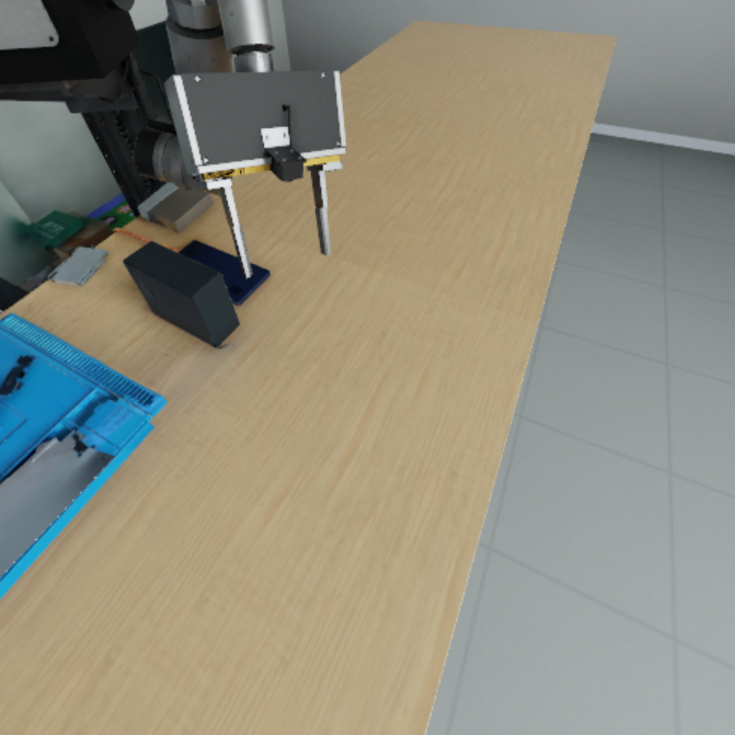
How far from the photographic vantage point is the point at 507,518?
1108mm

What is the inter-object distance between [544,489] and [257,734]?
1.012 meters

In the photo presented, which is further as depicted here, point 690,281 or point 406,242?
point 690,281

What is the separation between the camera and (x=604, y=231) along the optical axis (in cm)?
176.7

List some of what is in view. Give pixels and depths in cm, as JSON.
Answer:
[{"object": "black box", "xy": [209, 314], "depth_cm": 43.7}, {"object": "grey block", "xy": [184, 209], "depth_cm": 60.6}, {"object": "metal shield plate", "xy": [23, 507], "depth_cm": 35.9}]

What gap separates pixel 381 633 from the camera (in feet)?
1.090

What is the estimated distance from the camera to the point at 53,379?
447 millimetres

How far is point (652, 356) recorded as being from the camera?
139.3cm

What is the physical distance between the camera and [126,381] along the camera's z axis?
1.475 feet

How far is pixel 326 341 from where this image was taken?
48.5 cm

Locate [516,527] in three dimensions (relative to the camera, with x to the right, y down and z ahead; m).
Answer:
(0.375, 0.388, 1.097)

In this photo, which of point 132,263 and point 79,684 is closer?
point 79,684

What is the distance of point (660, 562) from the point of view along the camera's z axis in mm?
1062

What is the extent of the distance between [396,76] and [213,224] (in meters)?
0.750

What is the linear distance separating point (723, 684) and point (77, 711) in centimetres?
119.5

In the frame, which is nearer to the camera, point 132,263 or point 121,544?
point 121,544

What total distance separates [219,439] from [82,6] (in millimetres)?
612

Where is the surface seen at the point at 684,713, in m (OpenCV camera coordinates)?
(0.621, 0.665, 0.920)
